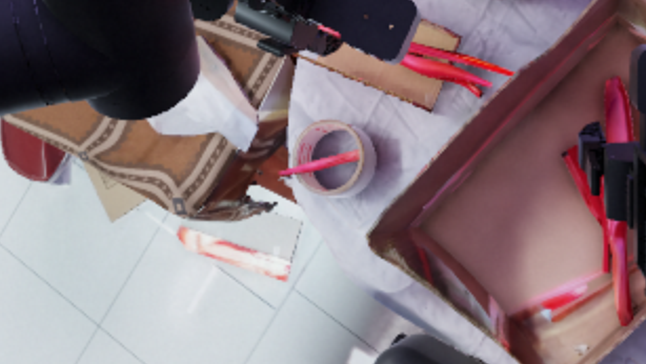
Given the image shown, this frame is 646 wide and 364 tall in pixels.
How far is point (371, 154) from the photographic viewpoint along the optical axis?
2.802 feet

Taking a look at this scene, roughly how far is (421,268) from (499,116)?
17.0 centimetres

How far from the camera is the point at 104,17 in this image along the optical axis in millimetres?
427

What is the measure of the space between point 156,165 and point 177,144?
38 millimetres

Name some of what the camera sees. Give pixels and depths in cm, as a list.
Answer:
- long red stick (617, 228): 73.9 cm

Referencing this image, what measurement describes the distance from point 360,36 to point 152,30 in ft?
0.524

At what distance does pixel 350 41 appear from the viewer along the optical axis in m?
0.549

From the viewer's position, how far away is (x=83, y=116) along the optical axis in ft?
3.374

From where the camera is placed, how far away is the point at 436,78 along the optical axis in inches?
32.91

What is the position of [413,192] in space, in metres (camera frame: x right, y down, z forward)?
(0.088, 0.010, 0.727)

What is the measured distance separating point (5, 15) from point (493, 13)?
53.2cm

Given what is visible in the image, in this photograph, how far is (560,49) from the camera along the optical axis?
2.216 feet

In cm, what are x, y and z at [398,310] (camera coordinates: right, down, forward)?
(8.8, 14.6, 86.7)

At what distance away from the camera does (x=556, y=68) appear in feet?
2.391

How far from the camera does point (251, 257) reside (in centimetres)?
150.6
